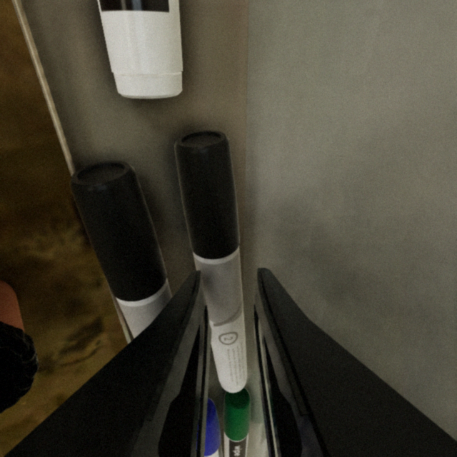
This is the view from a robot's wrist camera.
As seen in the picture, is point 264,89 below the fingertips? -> No.
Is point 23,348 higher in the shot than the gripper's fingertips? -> No.
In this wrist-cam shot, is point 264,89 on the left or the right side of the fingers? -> My answer: right.
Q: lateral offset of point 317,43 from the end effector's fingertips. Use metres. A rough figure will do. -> Approximately 0.02 metres right.
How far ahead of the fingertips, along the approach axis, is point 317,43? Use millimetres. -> Looks like 5 millimetres.
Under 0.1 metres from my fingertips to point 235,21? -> Yes
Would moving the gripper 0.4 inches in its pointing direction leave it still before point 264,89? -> Yes
